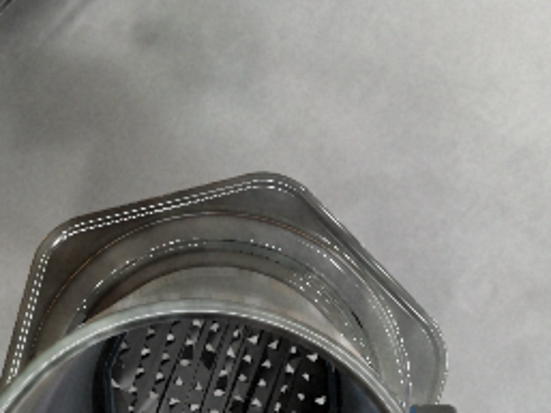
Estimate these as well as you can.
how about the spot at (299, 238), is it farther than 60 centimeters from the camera Nope.
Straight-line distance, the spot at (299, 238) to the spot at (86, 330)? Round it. Approx. 12 centimeters.
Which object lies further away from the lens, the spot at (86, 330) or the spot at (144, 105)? The spot at (144, 105).
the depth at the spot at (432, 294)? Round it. Approx. 35 centimeters.
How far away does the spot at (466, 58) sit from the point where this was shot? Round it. Approx. 35 centimeters.
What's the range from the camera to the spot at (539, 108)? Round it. Approx. 35 centimeters.
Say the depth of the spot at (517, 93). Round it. Approx. 35 centimeters.
